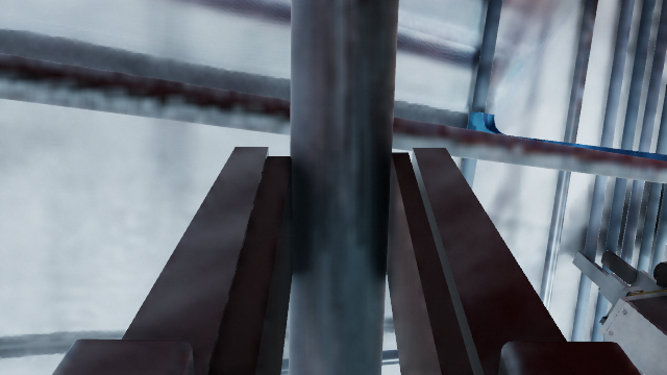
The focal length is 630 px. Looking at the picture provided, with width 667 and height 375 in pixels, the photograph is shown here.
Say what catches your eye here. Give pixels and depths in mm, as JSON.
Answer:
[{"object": "grey metal rod", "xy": [575, 97], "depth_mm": 640}]

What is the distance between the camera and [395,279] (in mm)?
69

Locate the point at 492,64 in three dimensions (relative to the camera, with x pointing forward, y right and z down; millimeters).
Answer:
(569, 144, -112)

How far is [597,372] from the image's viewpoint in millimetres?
33

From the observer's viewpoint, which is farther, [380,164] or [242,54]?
[242,54]

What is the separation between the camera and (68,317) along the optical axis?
1.382ft

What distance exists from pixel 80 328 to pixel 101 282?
34 millimetres

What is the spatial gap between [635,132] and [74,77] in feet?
2.25

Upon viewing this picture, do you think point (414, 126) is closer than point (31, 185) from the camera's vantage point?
Yes

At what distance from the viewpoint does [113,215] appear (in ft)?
1.39

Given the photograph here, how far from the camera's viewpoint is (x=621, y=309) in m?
0.58

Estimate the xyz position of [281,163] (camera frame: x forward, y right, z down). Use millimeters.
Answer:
(73, -6, -3)

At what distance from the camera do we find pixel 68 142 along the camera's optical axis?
0.41 meters

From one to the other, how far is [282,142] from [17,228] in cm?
19.3

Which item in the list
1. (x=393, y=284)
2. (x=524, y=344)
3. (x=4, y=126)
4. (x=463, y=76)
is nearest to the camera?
(x=524, y=344)

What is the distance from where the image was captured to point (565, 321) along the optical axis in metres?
0.71

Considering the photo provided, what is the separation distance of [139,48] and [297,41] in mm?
378

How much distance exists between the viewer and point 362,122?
0.229 ft
